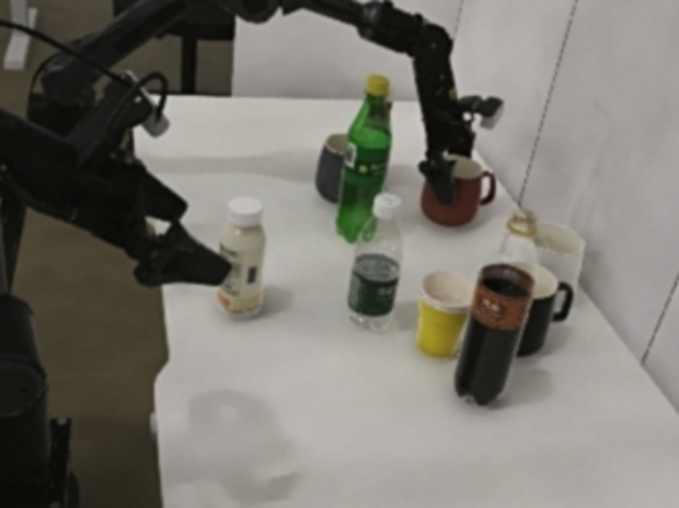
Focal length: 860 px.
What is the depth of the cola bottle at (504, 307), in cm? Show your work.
Physical size ≈ 6.1 cm
Edges: (472, 299), (528, 313)
Size in the image = √((528 − 472)² + (313 − 299)²) = 58 px
Distance from the camera = focal length × physical size / size in the image = 860 × 6.1 / 58 = 90.4 cm
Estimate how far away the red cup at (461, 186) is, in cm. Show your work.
Physical size ≈ 11.7 cm
Edges: (434, 223), (479, 163)
Size in the image = √((479 − 434)² + (223 − 163)²) = 75 px
Distance from the camera = focal length × physical size / size in the image = 860 × 11.7 / 75 = 134.2 cm
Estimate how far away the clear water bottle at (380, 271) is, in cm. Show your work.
Physical size ≈ 5.8 cm
Edges: (351, 267), (400, 275)
Size in the image = √((400 − 351)² + (275 − 267)²) = 50 px
Distance from the camera = focal length × physical size / size in the image = 860 × 5.8 / 50 = 99.8 cm
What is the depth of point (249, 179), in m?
1.36
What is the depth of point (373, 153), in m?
1.16
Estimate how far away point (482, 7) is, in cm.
153.5
